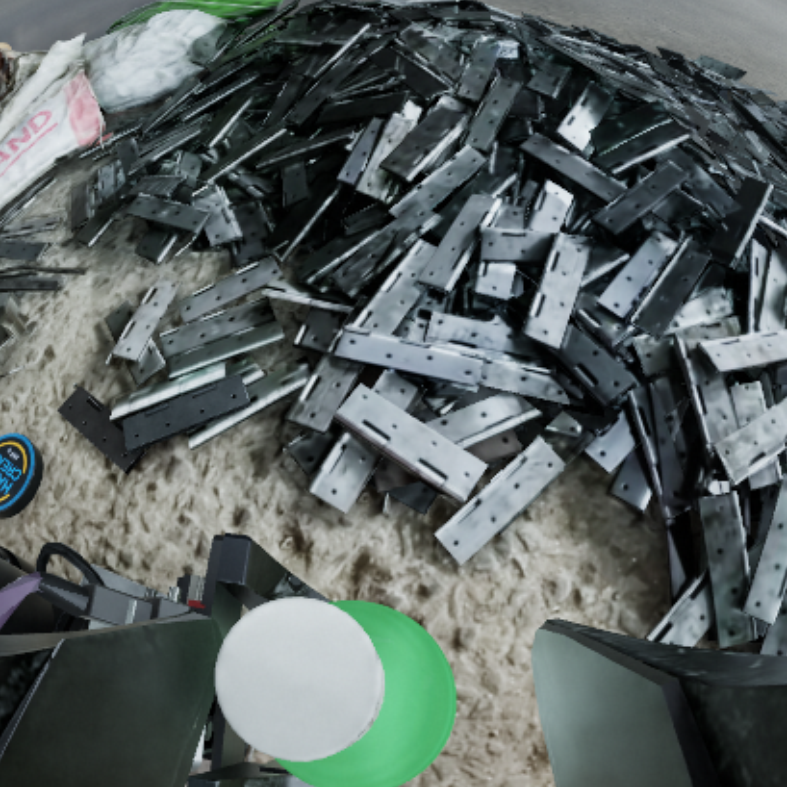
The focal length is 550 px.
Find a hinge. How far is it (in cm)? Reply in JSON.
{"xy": [420, 449], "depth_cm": 42.6}
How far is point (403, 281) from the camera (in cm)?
50.5
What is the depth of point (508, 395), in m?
0.457
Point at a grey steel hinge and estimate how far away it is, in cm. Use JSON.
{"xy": [183, 412], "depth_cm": 46.6}
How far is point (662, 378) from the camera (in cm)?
46.0
